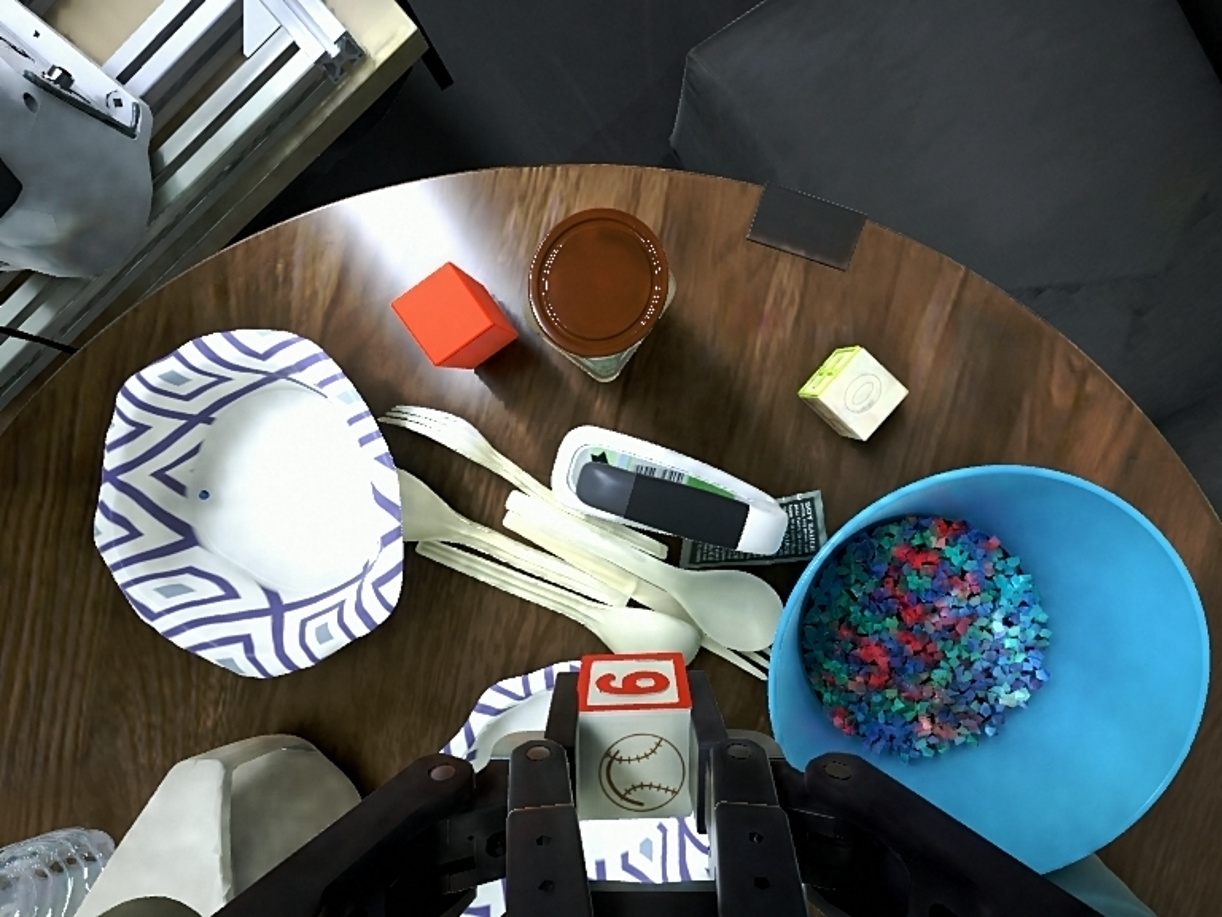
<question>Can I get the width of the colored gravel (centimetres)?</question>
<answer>11.8 centimeters</answer>
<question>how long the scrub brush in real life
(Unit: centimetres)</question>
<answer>10.1 centimeters</answer>
